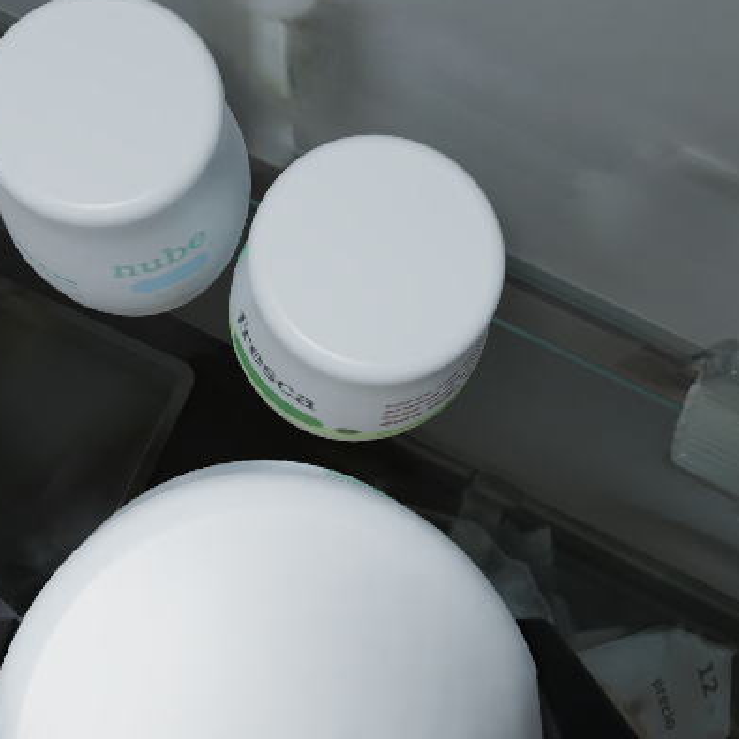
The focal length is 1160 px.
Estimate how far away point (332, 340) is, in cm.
20.0
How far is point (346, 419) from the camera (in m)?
0.227
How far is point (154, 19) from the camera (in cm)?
21.4
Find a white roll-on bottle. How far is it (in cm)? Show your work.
Pixel: (372, 323)
Endpoints: (244, 247), (487, 328)
Span in the image = √((487 - 244)² + (328 - 247)²) = 256 px
True span ≈ 4.5 cm
Distance from the camera = focal length × true span / span in the image = 1160 × 4.5 / 256 = 20.4 cm
